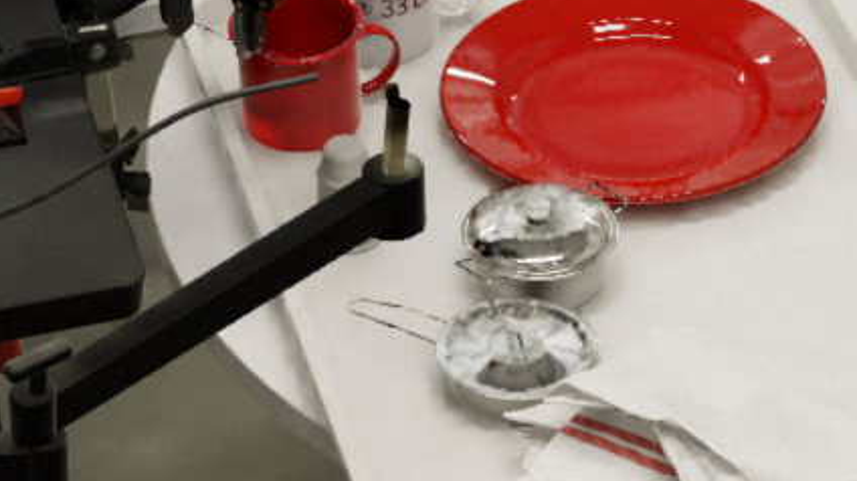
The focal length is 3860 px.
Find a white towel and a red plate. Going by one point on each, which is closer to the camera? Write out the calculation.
White towel: pixel (657, 374), depth ≈ 226.9 cm
Red plate: pixel (548, 69), depth ≈ 263.6 cm
Depths: 226.9 < 263.6
Closer: white towel
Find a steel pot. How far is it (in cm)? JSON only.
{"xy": [570, 292], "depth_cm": 241.9}
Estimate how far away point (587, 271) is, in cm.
241.6
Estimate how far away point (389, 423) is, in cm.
235.7
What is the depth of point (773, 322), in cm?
241.7
